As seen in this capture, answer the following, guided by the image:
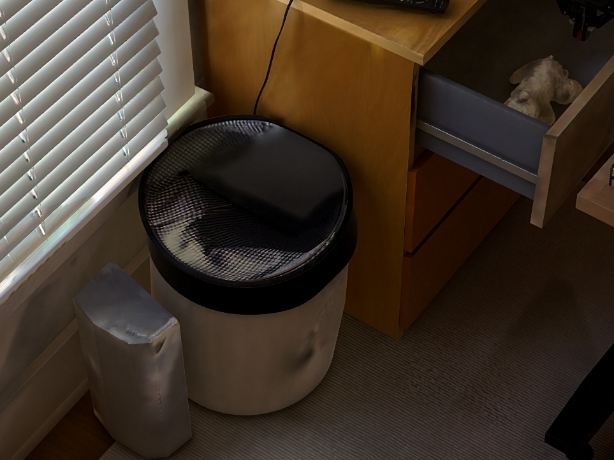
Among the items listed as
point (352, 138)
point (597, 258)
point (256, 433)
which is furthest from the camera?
point (597, 258)

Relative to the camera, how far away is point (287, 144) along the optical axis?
2.857 m

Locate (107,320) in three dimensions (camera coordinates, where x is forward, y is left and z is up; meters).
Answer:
(2.711, 0.348, -0.158)

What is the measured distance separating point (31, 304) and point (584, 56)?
3.646 ft

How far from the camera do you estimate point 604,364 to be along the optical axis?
9.614 feet

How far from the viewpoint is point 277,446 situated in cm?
296.0

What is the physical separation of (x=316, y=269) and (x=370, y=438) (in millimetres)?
433

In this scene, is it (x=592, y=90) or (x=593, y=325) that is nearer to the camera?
(x=592, y=90)

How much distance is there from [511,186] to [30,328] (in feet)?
2.968

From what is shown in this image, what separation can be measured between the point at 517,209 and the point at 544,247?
12.1cm

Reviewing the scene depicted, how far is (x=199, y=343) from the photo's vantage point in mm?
2841

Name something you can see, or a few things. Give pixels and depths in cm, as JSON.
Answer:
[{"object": "angular container", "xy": [131, 404], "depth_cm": 282.4}]

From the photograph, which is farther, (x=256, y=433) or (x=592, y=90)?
(x=256, y=433)

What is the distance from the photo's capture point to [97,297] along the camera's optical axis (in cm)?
274.8

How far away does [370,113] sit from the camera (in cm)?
272.0

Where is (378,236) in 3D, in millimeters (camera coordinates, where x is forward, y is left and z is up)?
(2933, -135, -11)

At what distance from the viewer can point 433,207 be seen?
9.522 ft

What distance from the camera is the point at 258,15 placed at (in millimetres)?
2735
